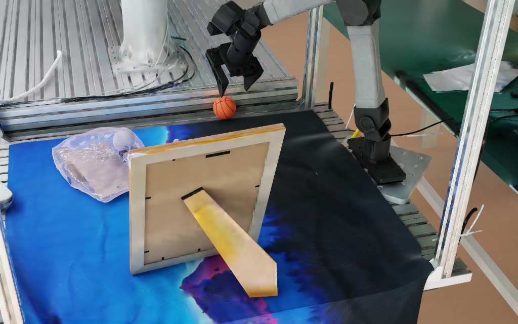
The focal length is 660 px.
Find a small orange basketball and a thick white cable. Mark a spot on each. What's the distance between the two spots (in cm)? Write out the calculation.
Small orange basketball: pixel (225, 106), depth ~ 180.5 cm
Thick white cable: pixel (47, 75), depth ~ 185.7 cm
Difference in the image plane ~ 51.0 cm
Depth difference = 185.7 - 180.5 = 5.2 cm
Distance = sqrt(difference in the image plane**2 + depth difference**2) = sqrt(51.0**2 + 5.2**2) = 51.3 cm
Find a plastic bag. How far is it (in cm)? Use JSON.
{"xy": [85, 160], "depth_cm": 155.2}
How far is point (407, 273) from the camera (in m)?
1.272
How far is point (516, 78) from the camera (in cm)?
211.5
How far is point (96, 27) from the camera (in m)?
2.254
